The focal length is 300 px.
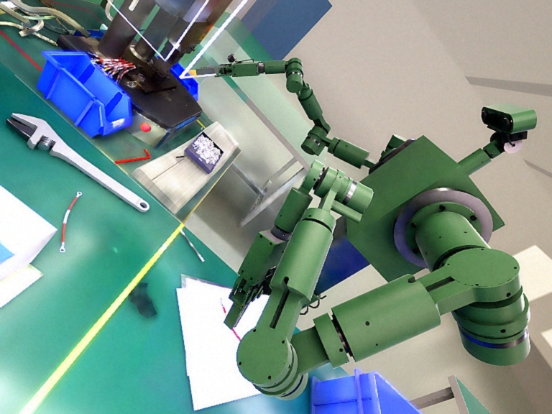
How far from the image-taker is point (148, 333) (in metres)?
0.535

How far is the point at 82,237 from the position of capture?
0.550 m

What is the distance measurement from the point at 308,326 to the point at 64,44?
2.220m

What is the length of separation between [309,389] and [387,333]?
18.28 inches

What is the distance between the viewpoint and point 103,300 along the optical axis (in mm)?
511

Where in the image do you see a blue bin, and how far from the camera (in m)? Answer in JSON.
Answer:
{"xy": [98, 100], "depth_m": 0.665}

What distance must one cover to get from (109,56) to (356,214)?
2.465 ft

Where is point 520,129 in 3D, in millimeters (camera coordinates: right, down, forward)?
(511, -162, 636)

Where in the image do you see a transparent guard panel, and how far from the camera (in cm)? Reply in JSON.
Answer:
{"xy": [215, 55], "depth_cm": 76.8}

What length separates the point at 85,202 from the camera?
0.599 m

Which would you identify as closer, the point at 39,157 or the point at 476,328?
the point at 476,328

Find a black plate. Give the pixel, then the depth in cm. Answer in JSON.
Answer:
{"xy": [151, 80], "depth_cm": 89.2}

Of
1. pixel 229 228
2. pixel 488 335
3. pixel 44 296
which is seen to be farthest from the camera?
pixel 229 228

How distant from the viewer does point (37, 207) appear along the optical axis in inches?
20.56

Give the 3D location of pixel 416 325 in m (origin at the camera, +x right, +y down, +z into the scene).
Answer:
(0.181, 0.154, 0.392)

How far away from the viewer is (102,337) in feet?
1.564

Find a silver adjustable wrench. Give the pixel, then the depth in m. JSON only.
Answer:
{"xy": [70, 155], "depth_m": 0.621}

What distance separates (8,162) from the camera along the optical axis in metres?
0.533

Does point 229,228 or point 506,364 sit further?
point 229,228

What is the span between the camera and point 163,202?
757 mm

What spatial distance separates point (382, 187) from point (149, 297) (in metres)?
0.616
